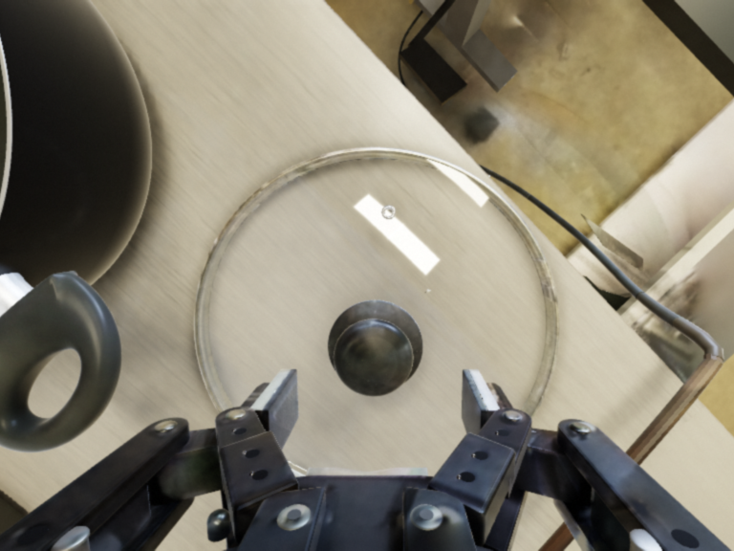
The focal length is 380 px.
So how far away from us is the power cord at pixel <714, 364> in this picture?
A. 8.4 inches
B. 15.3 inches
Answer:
A. 8.4 inches
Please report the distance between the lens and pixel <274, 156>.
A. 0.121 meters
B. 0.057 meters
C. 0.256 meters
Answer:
C. 0.256 meters
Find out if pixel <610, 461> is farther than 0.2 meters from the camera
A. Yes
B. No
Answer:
B. No
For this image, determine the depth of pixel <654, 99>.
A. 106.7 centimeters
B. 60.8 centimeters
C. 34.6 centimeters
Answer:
A. 106.7 centimeters
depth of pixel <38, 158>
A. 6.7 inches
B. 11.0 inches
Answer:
A. 6.7 inches
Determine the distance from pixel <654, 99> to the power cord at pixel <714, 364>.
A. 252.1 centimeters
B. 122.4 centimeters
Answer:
B. 122.4 centimeters
